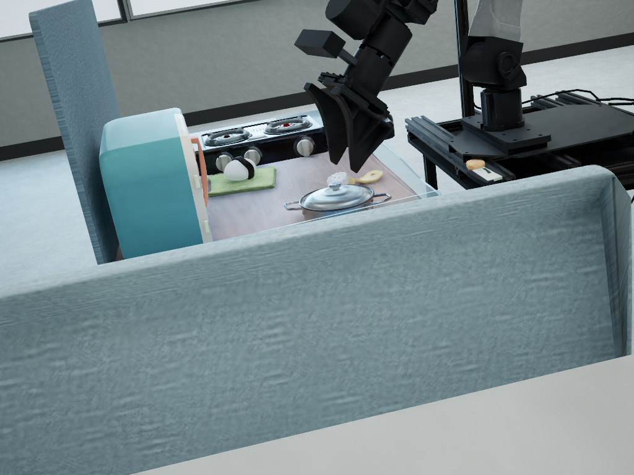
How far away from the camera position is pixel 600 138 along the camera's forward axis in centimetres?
108.6

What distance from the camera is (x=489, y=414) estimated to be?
1.819ft

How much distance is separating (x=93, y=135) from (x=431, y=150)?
2.090 feet

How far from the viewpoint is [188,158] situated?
85.4cm

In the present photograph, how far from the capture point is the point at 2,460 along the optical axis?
26.68 inches

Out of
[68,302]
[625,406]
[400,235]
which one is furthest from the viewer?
[400,235]

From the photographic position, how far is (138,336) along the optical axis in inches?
26.15

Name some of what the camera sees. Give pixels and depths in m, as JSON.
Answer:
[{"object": "white toy sushi", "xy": [247, 169], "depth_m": 1.148}, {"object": "teal toy microwave", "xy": [145, 158], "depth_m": 0.848}, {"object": "yellow brush", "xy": [367, 179], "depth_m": 1.085}]

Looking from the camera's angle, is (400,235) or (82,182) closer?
(400,235)

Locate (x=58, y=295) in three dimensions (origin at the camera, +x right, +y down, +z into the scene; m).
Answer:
(-0.211, 0.047, 0.595)

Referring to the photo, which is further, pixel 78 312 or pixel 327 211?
pixel 327 211

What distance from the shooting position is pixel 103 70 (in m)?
1.319

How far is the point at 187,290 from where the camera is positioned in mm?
657

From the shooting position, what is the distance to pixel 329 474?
1.698 ft

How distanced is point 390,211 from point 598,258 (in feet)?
0.806

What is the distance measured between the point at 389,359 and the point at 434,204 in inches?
7.04

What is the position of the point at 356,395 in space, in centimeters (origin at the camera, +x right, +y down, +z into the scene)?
(3.9, 15.7, 72.6)

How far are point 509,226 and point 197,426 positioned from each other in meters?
0.356
